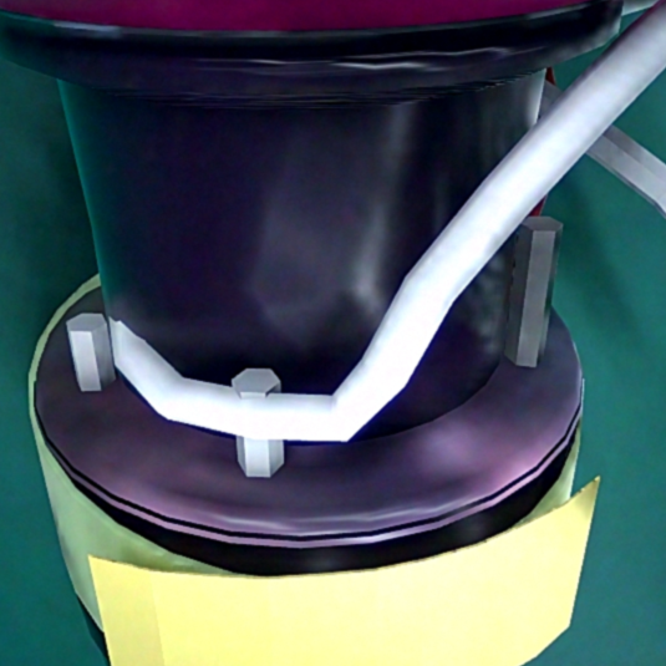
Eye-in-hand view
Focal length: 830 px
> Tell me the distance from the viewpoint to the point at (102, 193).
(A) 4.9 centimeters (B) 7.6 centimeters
B
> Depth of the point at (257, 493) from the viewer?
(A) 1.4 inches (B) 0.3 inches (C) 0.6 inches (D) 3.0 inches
D
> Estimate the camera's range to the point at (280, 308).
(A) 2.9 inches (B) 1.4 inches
A
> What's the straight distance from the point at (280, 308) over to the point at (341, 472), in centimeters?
1.7 centimeters
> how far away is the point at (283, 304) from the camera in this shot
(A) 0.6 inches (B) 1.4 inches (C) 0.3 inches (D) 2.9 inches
D
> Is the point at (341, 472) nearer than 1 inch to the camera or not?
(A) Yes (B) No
B
